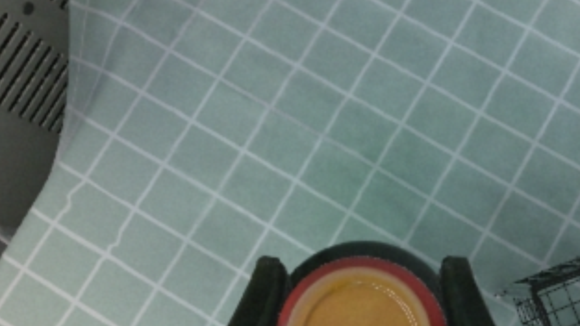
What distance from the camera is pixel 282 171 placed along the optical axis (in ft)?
1.503

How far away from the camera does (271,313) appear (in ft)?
0.367

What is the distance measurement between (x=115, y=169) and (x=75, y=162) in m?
0.033

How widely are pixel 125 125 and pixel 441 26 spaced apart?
0.847 ft

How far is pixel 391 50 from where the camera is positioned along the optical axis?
1.530ft

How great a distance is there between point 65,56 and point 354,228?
0.358 meters

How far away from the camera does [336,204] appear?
1.466 feet

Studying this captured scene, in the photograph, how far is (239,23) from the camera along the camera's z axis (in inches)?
19.24

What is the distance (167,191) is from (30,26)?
0.715ft

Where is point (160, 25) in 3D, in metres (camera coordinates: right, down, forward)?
(-0.100, -0.109, 0.497)

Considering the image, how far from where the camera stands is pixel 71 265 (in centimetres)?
46.8

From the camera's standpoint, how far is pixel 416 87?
0.456m

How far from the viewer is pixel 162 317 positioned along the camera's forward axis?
1.474ft

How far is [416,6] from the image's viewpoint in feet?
1.546

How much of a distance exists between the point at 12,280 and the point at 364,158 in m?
0.276

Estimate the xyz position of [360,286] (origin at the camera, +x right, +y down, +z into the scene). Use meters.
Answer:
(0.013, 0.023, 0.110)

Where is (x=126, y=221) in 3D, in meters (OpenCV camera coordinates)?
(-0.120, 0.044, 0.469)
